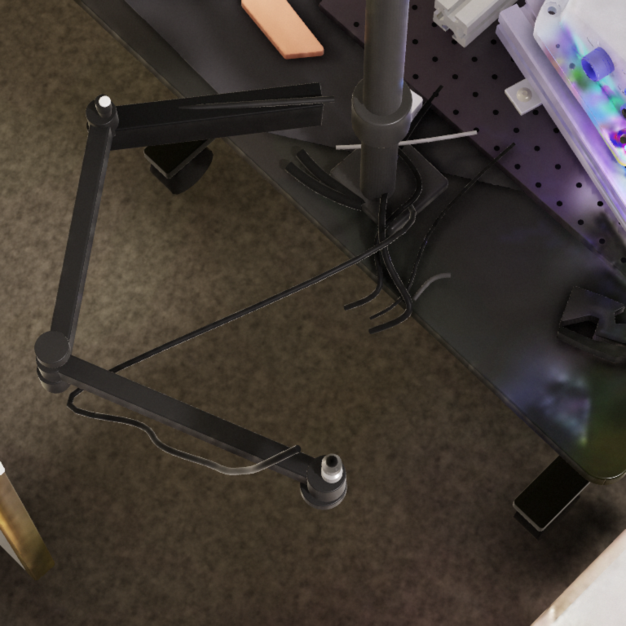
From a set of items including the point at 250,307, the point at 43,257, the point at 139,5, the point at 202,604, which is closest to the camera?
the point at 250,307

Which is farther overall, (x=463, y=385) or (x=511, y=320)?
(x=463, y=385)

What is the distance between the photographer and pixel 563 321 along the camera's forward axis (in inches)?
61.23

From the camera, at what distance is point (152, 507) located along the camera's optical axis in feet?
7.438

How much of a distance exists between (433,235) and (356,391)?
2.427 feet

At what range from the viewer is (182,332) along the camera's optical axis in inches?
92.46

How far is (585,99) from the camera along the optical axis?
1.563 metres

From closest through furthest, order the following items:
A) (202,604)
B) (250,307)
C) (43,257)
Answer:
(250,307), (202,604), (43,257)

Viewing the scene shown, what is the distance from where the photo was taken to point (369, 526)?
2.256m

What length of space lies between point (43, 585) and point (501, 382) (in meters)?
0.884

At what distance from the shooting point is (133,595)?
87.73 inches

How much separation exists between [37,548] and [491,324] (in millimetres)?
781

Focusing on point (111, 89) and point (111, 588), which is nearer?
point (111, 588)

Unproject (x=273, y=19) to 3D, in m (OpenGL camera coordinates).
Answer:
(-0.036, 0.266, -1.663)

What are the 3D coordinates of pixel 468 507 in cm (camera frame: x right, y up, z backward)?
(19.2, -24.0, -226.3)

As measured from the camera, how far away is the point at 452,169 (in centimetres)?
161.9

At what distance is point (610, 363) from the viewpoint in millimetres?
1555

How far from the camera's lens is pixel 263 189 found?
2.418 meters

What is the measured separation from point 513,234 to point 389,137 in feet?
0.632

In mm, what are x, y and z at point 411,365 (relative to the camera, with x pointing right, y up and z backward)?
(125, -67, -2329)

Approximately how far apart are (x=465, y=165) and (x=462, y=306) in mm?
134

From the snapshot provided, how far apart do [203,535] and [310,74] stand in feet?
2.578
